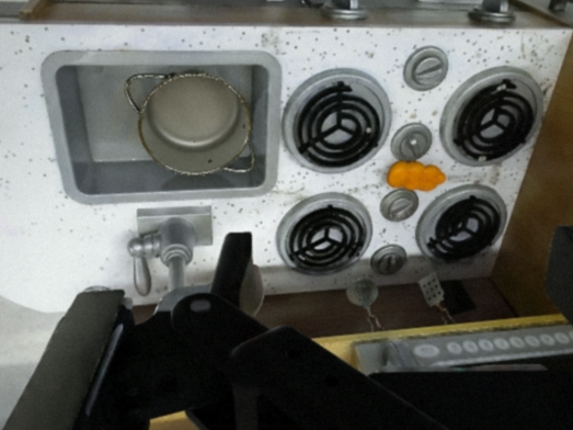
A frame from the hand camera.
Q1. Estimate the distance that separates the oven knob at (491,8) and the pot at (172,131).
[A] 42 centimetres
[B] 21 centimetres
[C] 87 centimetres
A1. [A]

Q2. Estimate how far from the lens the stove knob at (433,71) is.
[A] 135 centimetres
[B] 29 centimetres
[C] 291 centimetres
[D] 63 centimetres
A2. [D]

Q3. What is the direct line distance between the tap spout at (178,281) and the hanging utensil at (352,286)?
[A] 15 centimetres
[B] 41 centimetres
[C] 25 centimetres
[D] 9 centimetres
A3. [C]

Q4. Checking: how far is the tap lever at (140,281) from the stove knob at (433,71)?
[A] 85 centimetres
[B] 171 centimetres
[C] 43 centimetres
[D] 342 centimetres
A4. [C]

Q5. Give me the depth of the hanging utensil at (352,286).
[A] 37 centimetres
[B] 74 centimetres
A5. [B]

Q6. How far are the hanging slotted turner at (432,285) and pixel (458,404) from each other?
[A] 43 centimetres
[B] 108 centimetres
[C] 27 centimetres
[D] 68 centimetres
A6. [D]

